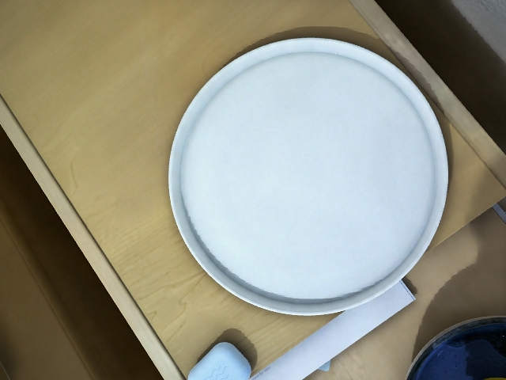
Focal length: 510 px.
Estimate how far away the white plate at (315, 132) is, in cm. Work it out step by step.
True size: about 26.8 cm
Edges: (168, 176), (448, 176)
Apparent size = 448 - 168 = 280 px
Distance = focal length * true size / apparent size = 510 * 26.8 / 280 = 48.8 cm
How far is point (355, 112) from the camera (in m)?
0.493
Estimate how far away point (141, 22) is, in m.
0.551
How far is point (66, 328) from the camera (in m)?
0.583
